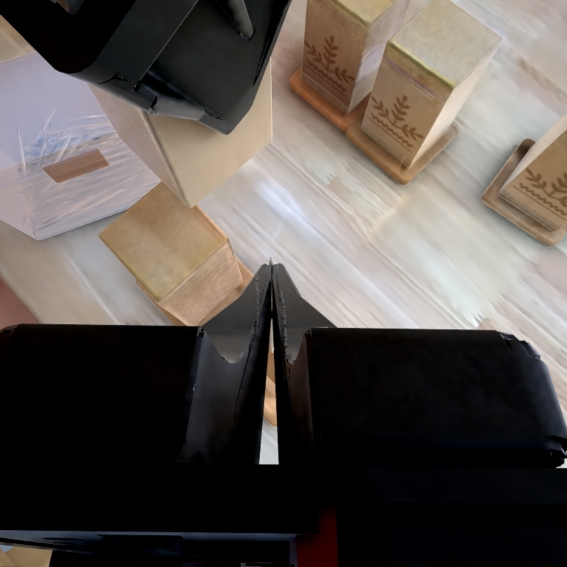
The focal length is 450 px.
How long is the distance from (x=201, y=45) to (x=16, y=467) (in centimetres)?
9.1

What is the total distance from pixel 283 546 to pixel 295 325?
40mm

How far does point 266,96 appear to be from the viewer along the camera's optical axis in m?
0.15

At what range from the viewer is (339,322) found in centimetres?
27.8

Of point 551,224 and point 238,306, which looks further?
point 551,224

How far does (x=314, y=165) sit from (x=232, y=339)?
0.782ft

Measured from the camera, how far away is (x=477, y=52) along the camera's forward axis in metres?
0.23

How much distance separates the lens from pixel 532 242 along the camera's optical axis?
0.29m

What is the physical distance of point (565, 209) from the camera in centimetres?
26.3

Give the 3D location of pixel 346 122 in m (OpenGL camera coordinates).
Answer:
(0.042, 0.108, -0.303)

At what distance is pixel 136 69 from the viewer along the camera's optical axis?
0.06 meters

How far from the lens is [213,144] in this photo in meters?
0.14

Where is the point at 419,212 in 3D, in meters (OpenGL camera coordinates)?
(0.089, 0.047, -0.296)

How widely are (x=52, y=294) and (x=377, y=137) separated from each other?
0.753 feet

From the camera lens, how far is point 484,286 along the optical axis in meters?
0.28

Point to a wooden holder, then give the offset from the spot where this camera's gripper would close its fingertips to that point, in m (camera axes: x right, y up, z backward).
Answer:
[356,111], offset (0.054, 0.108, -0.158)

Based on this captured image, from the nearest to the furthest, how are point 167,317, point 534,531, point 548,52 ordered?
1. point 534,531
2. point 167,317
3. point 548,52
